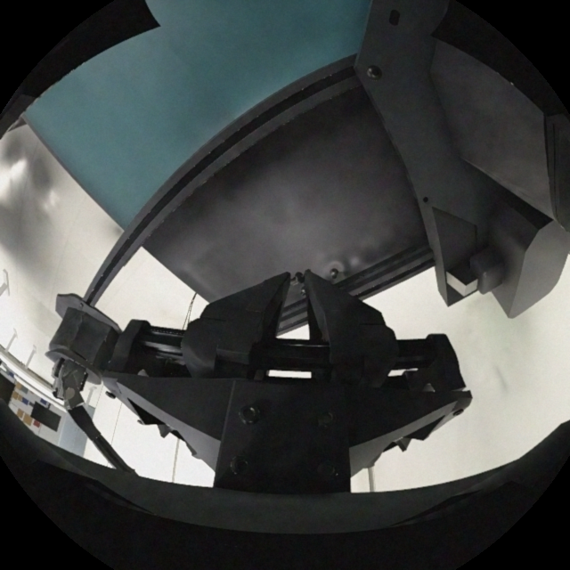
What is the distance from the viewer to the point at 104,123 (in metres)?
0.104

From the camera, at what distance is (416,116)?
0.085m

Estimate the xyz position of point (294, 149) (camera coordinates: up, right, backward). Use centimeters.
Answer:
(9.5, 0.7, -14.1)

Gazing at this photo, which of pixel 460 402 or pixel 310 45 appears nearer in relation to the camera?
pixel 460 402

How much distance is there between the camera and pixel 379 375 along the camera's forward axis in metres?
0.074

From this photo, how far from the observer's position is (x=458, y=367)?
73mm

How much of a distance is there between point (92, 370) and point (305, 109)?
1.140ft

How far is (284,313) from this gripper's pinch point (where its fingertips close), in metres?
0.095

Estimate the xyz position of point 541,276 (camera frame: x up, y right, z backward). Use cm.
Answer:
(0.7, 21.6, -10.5)

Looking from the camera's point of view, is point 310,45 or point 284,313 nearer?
point 310,45

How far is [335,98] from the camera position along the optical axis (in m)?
0.114

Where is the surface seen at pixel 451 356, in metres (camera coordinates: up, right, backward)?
(-0.030, 0.070, -0.076)

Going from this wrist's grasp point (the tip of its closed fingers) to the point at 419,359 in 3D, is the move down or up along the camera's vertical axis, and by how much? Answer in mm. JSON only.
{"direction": "down", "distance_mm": 37}

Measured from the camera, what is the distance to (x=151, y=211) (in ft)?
0.496

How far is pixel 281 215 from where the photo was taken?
0.177 metres

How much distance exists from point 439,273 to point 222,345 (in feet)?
0.671

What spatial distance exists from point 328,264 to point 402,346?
13.3cm

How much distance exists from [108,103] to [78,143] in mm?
47

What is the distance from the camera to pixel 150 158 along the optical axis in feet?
0.429

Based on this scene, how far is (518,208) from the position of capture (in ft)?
0.309

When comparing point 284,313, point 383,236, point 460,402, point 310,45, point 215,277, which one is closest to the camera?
point 460,402

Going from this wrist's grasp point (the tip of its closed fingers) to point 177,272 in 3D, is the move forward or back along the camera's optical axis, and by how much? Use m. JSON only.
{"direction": "forward", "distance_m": 0.055}

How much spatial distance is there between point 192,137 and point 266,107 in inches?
2.20

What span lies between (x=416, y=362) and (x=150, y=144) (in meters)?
0.210

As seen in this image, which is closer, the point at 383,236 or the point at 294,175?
the point at 294,175

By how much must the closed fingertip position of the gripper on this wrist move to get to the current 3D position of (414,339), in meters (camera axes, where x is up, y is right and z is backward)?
(-0.030, 0.049, 0.072)

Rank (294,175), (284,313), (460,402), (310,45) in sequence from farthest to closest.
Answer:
(284,313), (294,175), (310,45), (460,402)
